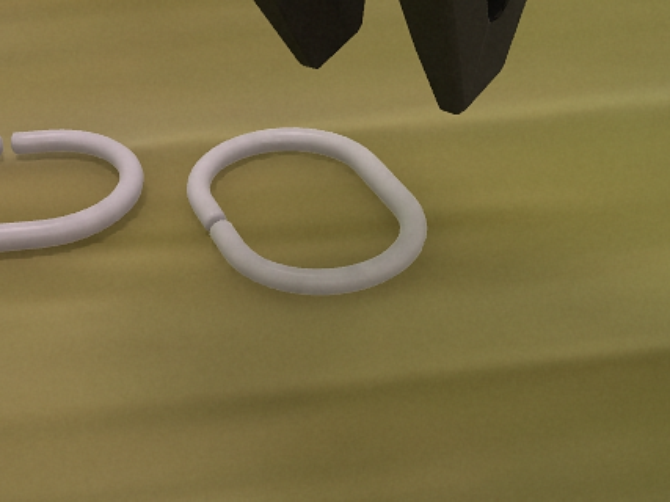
(1) Report the depth value at the white plastic ring at pixel (269,137).
Solution: ~24.5cm
(2) What's the depth to the spot at pixel (24,135)?
Solution: ~24.5cm
(3) Please tell me the depth of the spot at pixel (276,2) as seen from the camera.
Solution: ~17.8cm
(4) Tell me the distance from the camera to the spot at pixel (493,0).
Solution: ~17.5cm
(5) What is the depth value of the spot at pixel (416,229)?
Solution: ~21.7cm
(6) In the actual world, the spot at pixel (317,35) is how far from the white plastic ring at pixel (269,137)?
Solution: ~5.8cm
(7) Quick one: depth of the spot at pixel (102,203)?
Solution: ~22.3cm
(8) Tell me if the spot at pixel (214,156) is beyond 37cm from the camera. Return a boolean.
Solution: false
